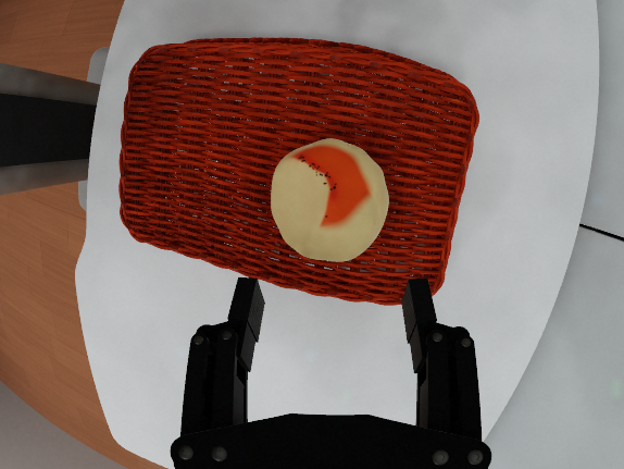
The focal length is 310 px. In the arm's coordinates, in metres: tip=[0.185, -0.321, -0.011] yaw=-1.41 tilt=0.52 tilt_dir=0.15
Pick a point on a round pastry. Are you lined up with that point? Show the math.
Round pastry: at (341, 185)
Spot straight below the gripper: (334, 249)
Gap right in the image ~ 0.004 m
Gap up in the image ~ 0.043 m
Image right, in the arm's axes = (cos(yaw), sin(yaw)) = (cos(-1.41), sin(-1.41)) = (0.160, -0.987)
Image up, in the arm's axes = (-sin(yaw), cos(yaw)) = (0.987, 0.160)
Move = gap right * image right + gap up * image up = 0.004 * (0.160, -0.987) + 0.043 * (0.987, 0.160) = (0.043, 0.003) m
New position = tip + move = (0.185, -0.321) + (0.043, 0.003) = (0.228, -0.318) m
Length of the move = sqrt(0.043**2 + 0.003**2) = 0.043 m
Lined up (within 0.02 m)? 0.043 >= 0.02, so no
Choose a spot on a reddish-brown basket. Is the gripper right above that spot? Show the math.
Reddish-brown basket: at (141, 105)
Spot straight below the gripper: (334, 249)
Gap right in the image ~ -0.128 m
Gap up in the image ~ 0.092 m
Image right, in the arm's axes = (cos(yaw), sin(yaw)) = (cos(-1.41), sin(-1.41)) = (0.160, -0.987)
Image up, in the arm's axes = (-sin(yaw), cos(yaw)) = (0.987, 0.160)
Move = gap right * image right + gap up * image up = -0.128 * (0.160, -0.987) + 0.092 * (0.987, 0.160) = (0.070, 0.141) m
New position = tip + move = (0.185, -0.321) + (0.070, 0.141) = (0.255, -0.180) m
Length of the move = sqrt(0.070**2 + 0.141**2) = 0.157 m
Lined up (within 0.02 m)? 0.157 >= 0.02, so no
